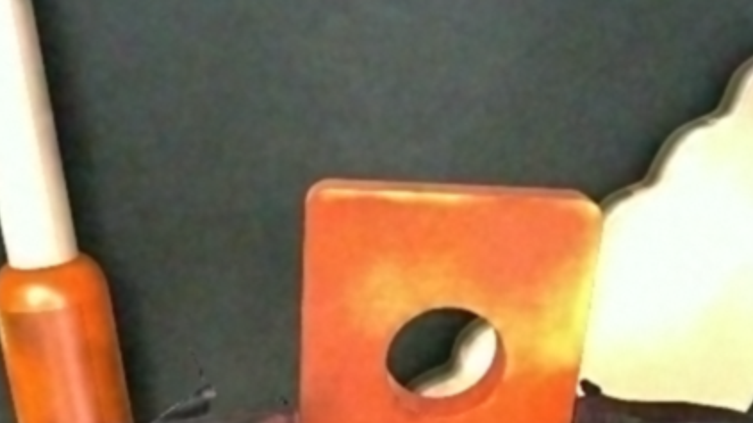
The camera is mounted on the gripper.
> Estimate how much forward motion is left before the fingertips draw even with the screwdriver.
4.2 centimeters.
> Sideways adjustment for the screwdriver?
Left 5.4 centimeters.
